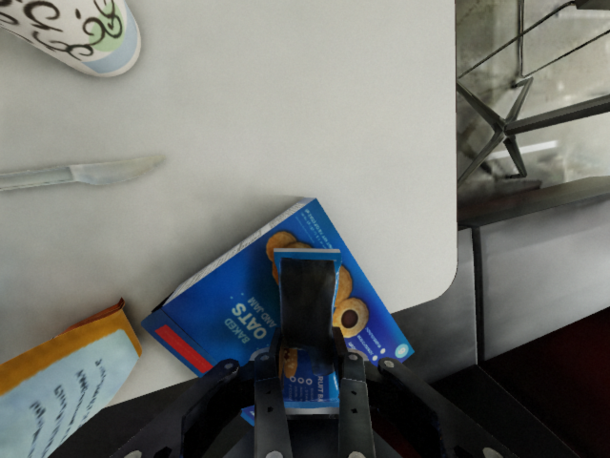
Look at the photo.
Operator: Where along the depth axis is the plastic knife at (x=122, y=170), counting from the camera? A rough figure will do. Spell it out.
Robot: sixteen centimetres
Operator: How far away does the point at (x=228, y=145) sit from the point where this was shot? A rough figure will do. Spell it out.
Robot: eighteen centimetres
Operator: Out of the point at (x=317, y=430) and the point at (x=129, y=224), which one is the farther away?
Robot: the point at (x=129, y=224)
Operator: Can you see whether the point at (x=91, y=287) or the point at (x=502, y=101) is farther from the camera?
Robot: the point at (x=502, y=101)
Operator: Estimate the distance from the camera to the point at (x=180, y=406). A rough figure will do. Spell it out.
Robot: nine centimetres
